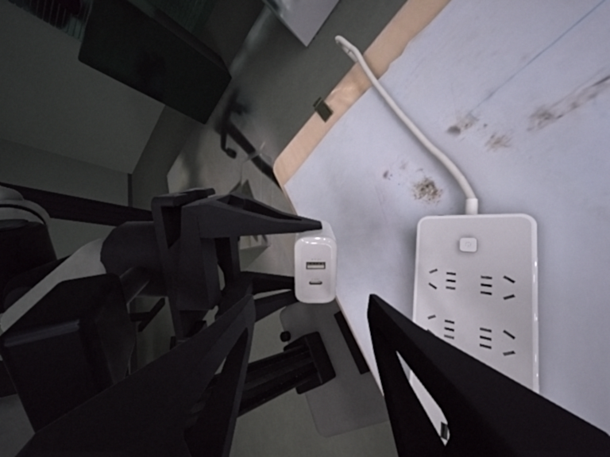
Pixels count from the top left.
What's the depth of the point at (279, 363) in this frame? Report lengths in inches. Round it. 27 inches
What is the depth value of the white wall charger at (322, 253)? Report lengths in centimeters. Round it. 15 centimeters
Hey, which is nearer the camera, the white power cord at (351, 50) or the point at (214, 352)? the point at (214, 352)
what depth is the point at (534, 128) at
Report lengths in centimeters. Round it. 21 centimeters
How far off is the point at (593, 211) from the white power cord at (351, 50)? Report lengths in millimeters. 353 millimeters
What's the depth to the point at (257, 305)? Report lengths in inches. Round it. 6 inches
